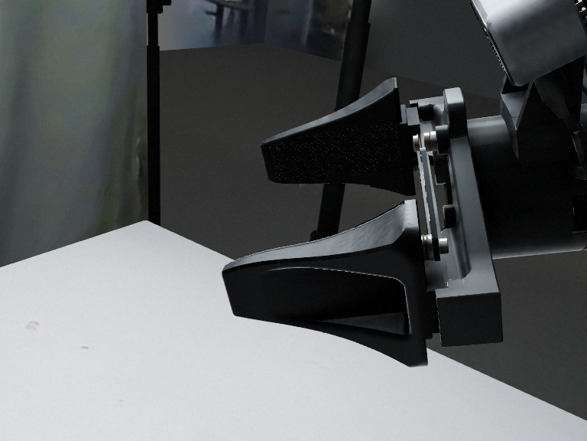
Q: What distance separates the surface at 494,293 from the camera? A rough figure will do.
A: Maybe 0.21 m.
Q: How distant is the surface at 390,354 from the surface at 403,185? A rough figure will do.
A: That's roughly 0.12 m.
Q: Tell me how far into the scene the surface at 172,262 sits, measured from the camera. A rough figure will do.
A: It's 0.89 m away.
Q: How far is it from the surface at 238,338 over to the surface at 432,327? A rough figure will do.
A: The distance is about 0.54 m.
